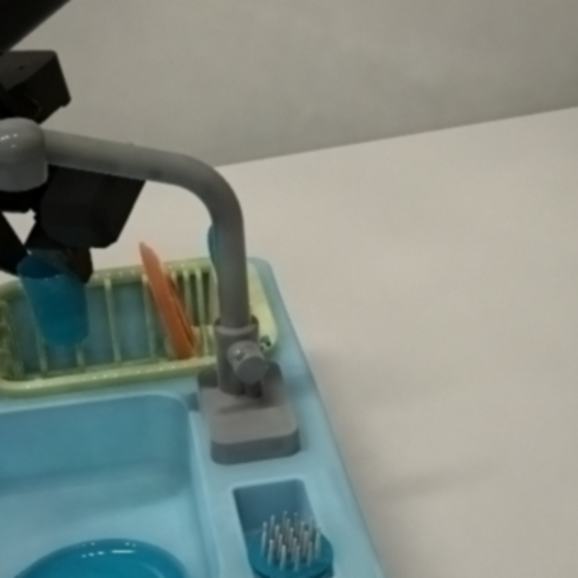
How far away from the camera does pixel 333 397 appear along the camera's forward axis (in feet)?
3.655

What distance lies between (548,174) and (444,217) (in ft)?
0.426

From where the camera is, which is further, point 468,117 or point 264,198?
point 468,117

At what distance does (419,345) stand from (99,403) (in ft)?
1.019

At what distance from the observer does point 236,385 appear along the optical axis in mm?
906

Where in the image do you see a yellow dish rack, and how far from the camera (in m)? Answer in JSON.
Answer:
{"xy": [132, 372], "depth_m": 0.951}

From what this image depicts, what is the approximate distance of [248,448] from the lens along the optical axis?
0.871 meters

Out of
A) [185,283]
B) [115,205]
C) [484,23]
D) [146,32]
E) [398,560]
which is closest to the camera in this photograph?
[115,205]

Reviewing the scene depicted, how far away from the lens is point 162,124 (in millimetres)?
1452

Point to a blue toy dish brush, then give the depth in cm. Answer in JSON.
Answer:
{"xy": [288, 557], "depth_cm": 79.2}

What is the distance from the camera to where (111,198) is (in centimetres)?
87.6

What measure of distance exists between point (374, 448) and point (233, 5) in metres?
0.526

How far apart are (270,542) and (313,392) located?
0.555 ft

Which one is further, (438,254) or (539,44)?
(539,44)

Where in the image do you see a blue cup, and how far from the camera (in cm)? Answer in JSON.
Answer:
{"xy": [71, 310], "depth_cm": 98.4}

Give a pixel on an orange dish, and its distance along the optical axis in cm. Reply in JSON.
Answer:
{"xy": [165, 297], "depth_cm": 97.7}

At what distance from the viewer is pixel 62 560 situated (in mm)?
892

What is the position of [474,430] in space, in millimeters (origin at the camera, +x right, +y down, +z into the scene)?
(125, 96, 1067)

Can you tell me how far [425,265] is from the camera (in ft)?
4.215

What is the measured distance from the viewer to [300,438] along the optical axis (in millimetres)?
882

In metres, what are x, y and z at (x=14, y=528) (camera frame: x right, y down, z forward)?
(-0.160, 0.139, 0.931)
